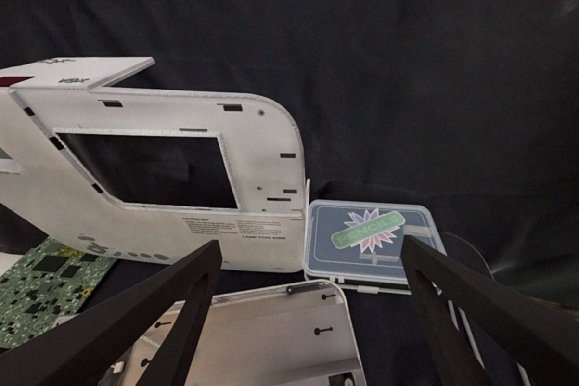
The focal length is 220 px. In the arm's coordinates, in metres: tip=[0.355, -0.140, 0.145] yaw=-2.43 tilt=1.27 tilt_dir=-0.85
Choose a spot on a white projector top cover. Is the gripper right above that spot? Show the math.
White projector top cover: at (26, 190)
Spot straight below the gripper: (313, 327)
Offset right in the picture ~ -0.271 m
Offset up in the picture ~ 0.086 m
Picture right, in the arm's axes = (cos(yaw), sin(yaw)) = (cos(-2.43), sin(-2.43)) = (-0.757, -0.653)
Picture up, in the arm's axes = (-sin(yaw), cos(yaw)) = (0.653, -0.757)
Move = offset right * picture right + offset up * picture up = -0.271 * (-0.757, -0.653) + 0.086 * (0.653, -0.757) = (0.261, 0.112) m
Target = tip + move = (0.355, -0.140) + (0.261, 0.112) = (0.616, -0.028) m
Length of the move = sqrt(0.261**2 + 0.112**2) = 0.284 m
Lined up (within 0.02 m)? 0.284 >= 0.02, so no
